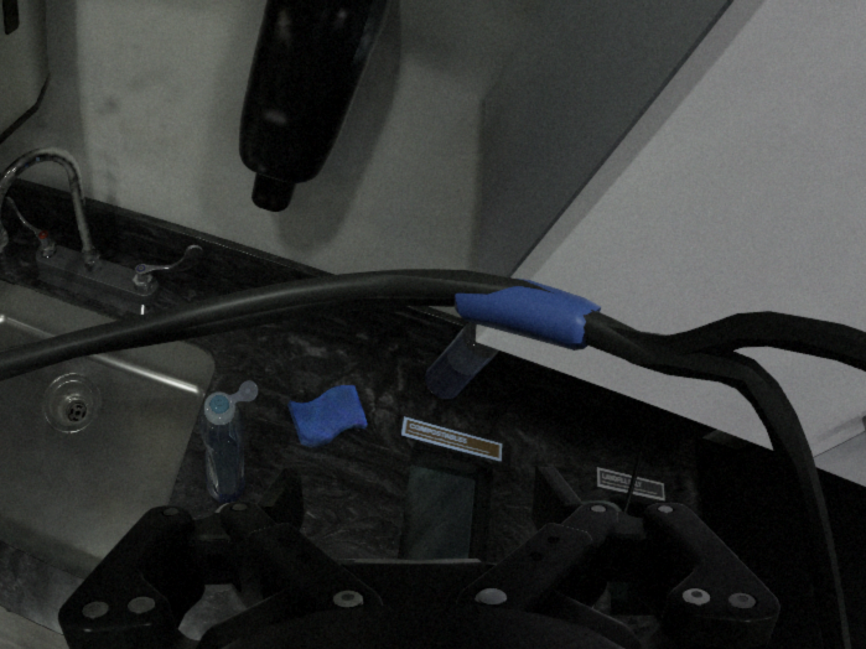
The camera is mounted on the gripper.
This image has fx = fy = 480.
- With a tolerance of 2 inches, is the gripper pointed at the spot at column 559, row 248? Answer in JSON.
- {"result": false}
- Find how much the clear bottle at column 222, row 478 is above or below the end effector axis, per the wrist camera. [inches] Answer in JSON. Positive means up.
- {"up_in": -4.9}
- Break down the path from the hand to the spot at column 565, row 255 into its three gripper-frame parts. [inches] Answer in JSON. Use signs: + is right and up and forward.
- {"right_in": 2.7, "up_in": 3.6, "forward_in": 1.8}
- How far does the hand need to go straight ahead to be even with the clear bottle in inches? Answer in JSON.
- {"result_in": 11.9}
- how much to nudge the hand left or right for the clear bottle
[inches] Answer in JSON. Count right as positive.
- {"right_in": -8.6}
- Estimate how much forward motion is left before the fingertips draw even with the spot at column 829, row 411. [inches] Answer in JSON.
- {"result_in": 4.4}
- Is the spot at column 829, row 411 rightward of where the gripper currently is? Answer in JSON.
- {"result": true}
